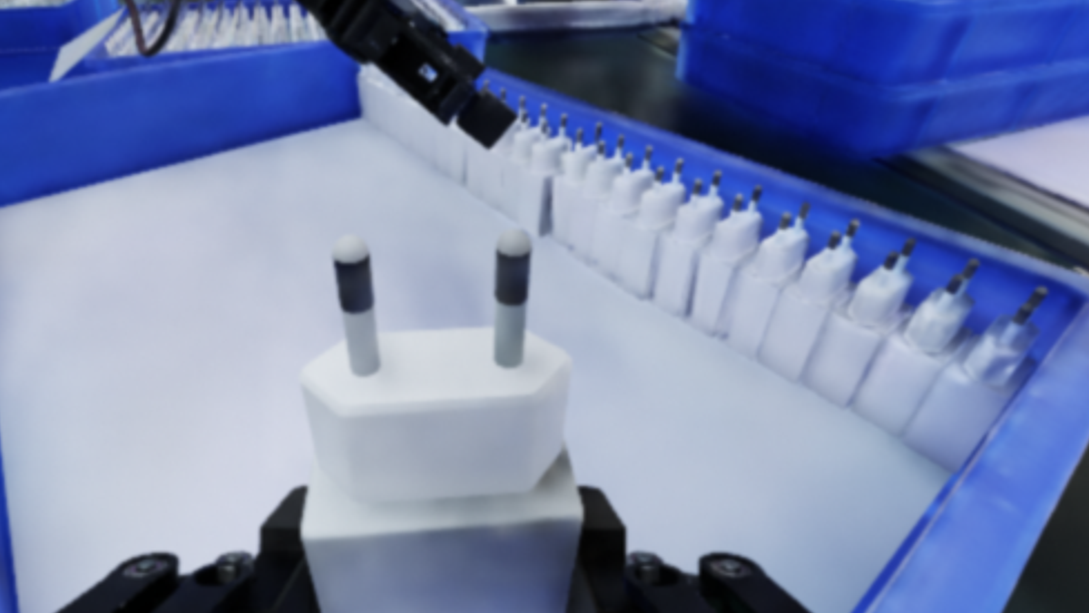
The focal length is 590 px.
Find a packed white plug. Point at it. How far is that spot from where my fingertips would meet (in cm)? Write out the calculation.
Where the fingertips would meet: at (446, 547), depth ≈ 9.7 cm
Packed white plug: at (805, 297), depth ≈ 28.8 cm
Forward = object depth − fingertip depth = 28.8 − 9.7 = 19.1 cm
Right of the fingertips ≈ 16.9 cm
Down from the fingertips ≈ -2.6 cm
Straight-line distance = √(forward² + right² + down²) = √(19.1² + 16.9² + (-2.6)²) = 25.6 cm
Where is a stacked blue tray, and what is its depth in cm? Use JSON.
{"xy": [880, 47], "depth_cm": 51.4}
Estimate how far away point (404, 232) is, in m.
0.44
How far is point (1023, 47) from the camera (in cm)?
55.2
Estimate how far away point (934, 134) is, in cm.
57.3
